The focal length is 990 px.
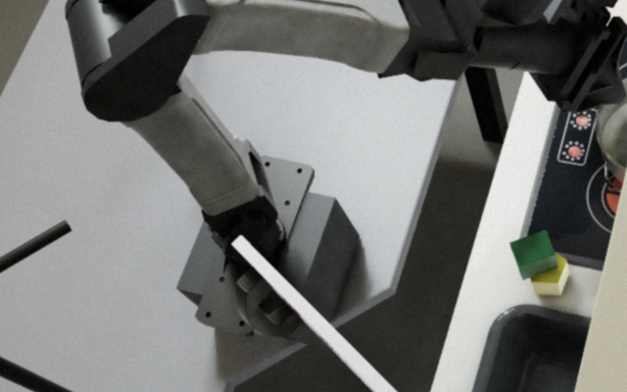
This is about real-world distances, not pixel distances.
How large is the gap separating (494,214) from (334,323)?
0.810ft

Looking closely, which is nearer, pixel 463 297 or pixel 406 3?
pixel 406 3

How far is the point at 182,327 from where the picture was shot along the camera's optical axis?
1.19 m

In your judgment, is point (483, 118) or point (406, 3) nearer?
point (406, 3)

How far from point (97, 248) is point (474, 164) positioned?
678 millimetres

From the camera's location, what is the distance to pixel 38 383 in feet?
2.80

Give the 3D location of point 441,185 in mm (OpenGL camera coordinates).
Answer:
(216, 17, -1659)

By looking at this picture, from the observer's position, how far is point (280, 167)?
3.631ft

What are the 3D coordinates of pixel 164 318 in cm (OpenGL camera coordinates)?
(-17.8, -14.7, -120.3)

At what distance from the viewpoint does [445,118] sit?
47.62 inches

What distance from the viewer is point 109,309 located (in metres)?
1.23

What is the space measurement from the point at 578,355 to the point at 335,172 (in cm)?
38.7

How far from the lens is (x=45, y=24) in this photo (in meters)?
1.46

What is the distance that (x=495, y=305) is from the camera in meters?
0.97

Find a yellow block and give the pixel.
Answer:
(556, 277)

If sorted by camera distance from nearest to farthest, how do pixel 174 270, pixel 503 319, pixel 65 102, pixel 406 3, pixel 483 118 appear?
1. pixel 406 3
2. pixel 503 319
3. pixel 174 270
4. pixel 65 102
5. pixel 483 118

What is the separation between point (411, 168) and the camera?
1.19 metres

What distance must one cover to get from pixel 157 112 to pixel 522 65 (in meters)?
0.33
